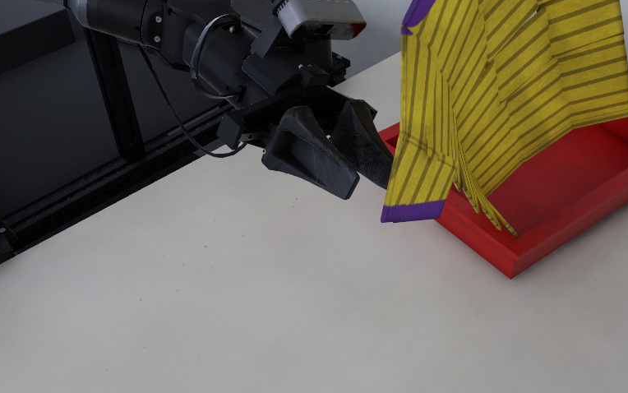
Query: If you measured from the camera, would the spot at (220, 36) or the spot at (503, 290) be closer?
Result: The closer one is the spot at (220, 36).
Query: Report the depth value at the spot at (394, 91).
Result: I'd estimate 1220 mm.
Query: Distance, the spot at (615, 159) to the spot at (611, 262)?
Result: Best guess: 207 mm.
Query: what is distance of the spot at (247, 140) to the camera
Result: The camera is 531 mm from the spot at (247, 140).
